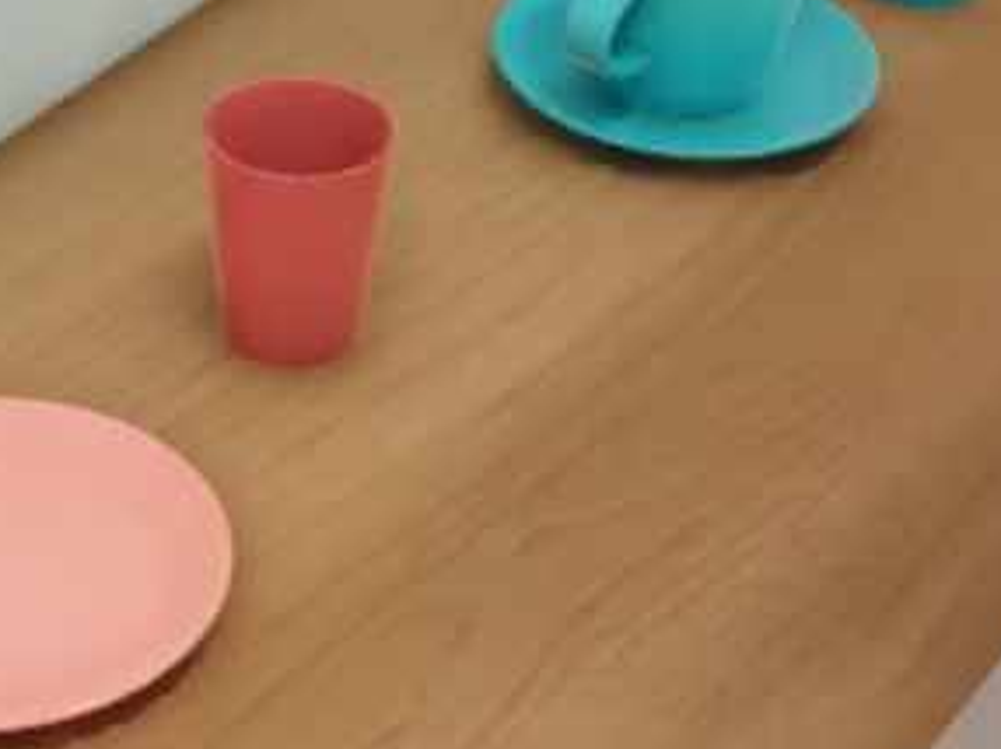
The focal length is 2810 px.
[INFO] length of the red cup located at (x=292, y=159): 6.4 cm.
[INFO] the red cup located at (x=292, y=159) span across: 3.7 cm.
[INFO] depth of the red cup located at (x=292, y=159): 62.7 cm.
